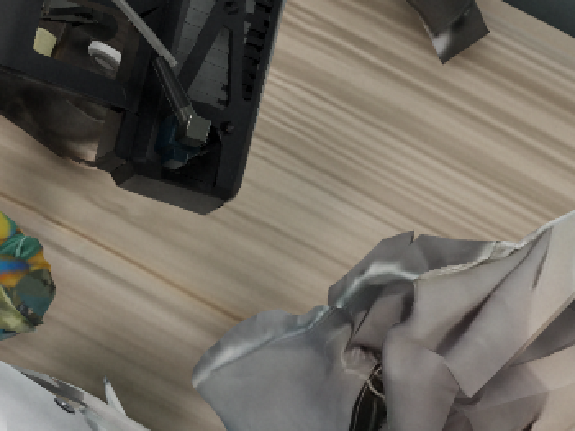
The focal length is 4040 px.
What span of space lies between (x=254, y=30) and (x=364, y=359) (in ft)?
0.694

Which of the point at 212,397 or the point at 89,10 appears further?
the point at 212,397

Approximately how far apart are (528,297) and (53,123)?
179 mm

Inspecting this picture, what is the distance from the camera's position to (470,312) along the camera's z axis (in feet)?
4.337

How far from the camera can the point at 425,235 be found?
1.348m

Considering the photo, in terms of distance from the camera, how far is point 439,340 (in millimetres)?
1321

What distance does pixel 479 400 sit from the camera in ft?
4.360

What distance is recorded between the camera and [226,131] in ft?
3.765

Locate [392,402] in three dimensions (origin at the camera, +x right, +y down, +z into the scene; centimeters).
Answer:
(3.4, 6.1, 131.9)

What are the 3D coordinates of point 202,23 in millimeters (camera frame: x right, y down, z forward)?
(-24, -54, 1150)

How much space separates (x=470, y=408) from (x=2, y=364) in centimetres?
55.1

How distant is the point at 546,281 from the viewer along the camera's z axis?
132.5 cm

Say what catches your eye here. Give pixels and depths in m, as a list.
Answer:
- grey fabric scrap [534,356]: 1.340 m

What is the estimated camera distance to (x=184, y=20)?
114.7cm

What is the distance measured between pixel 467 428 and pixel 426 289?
0.157 feet

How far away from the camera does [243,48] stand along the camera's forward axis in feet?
3.777
